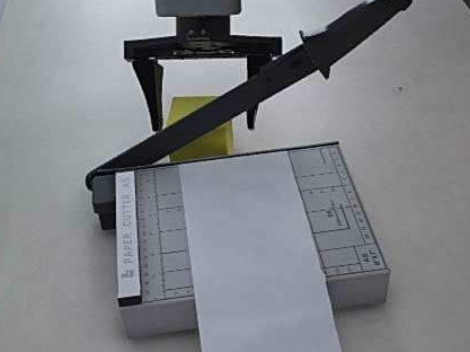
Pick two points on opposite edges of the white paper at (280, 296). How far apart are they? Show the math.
True size ≈ 10.4 cm
Endpoints: (196, 309), (326, 290)
Size in the image = √((326 − 196)² + (309 − 290)²) = 131 px
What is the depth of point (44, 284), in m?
0.68
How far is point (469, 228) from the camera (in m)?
0.71
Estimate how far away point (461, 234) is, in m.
0.70
